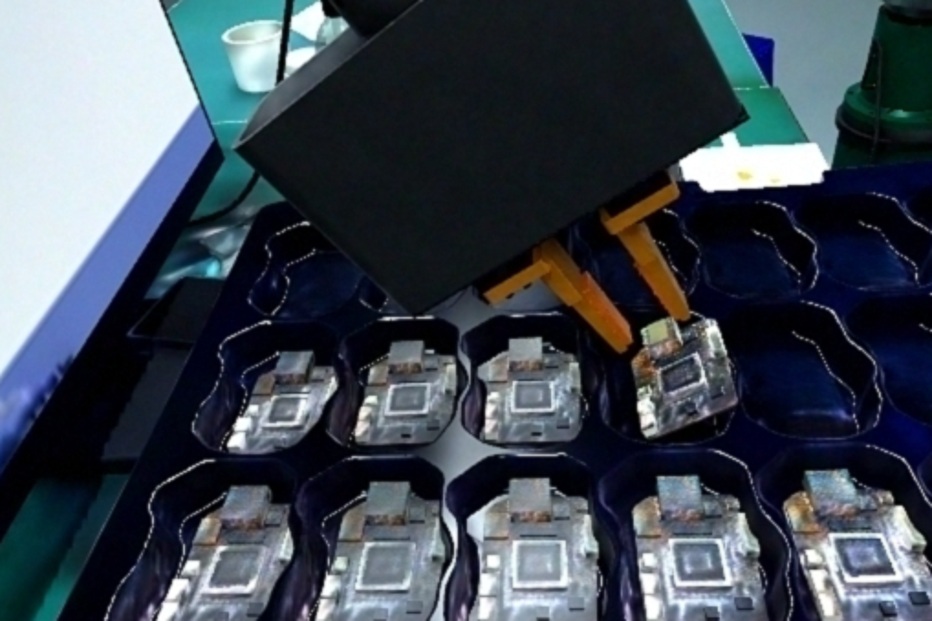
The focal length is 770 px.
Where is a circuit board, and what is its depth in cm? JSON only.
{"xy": [671, 391], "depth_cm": 30.4}
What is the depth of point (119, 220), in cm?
54.7
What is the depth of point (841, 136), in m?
0.978
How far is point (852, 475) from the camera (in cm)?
27.4
